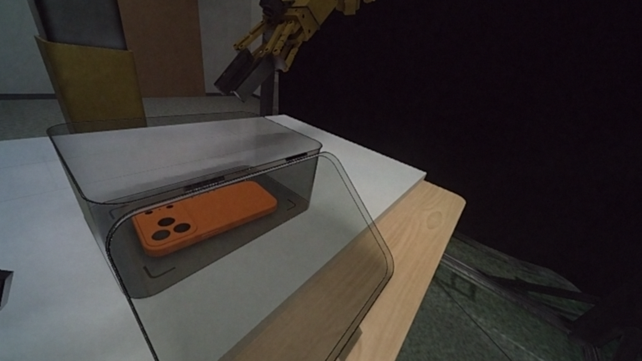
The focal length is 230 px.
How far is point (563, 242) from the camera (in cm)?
105.2
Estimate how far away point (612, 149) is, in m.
0.844
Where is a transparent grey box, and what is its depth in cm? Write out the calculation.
Location: (277, 214)
Edge pixels: (99, 248), (378, 230)
Size in the image = √((378 - 99)² + (248 - 230)²) = 280 px
Real size ≈ 25.9 cm
Distance from the camera = focal length · real size / size in the image = 230 · 25.9 / 280 = 21.3 cm
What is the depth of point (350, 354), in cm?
19.7
